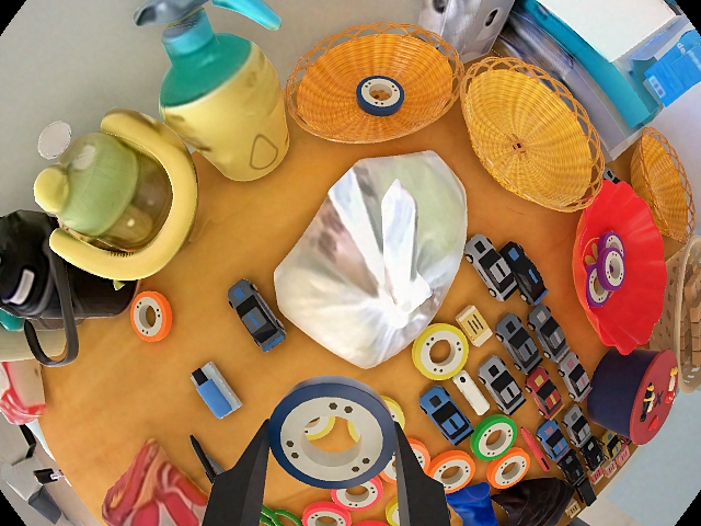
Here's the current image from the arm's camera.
(1) Compute the depth of the red wavy plate located at column 647, row 284 in camera coordinates.
(A) 39.7 cm
(B) 23.0 cm
Solution: B
(2) Would you say the navy tape roll located at column 332, row 393 sits under 14 cm away from the camera?
(A) Yes
(B) No
Solution: A
(3) Which is further off, the yellow spray bottle located at column 238, row 100 or the orange tape roll located at column 144, row 302?
(A) the yellow spray bottle
(B) the orange tape roll
Solution: B
(4) Need depth of the round tin located at column 616, row 392 from the camera.
(A) 5.4 cm
(B) 19.9 cm
(C) 10.3 cm
Solution: B
(5) depth check: pixel column 196, row 194 vs the toy car located at column 490, row 265, which is farther
(A) the toy car located at column 490, row 265
(B) pixel column 196, row 194
Solution: A
(6) Verify: the oval yellow basket located at column 330, row 93 has smaller depth from the camera than pixel column 25, row 273.
(A) No
(B) Yes
Solution: A
(7) Any idea how far the navy tape roll located at column 332, row 393 is from the orange tape roll located at column 144, row 302?
(A) 12.0 cm
(B) 25.2 cm
Solution: B
(8) what is distance of pixel column 460, row 365 to the camera
(A) 40.1 cm
(B) 24.1 cm
(C) 14.5 cm
Solution: B
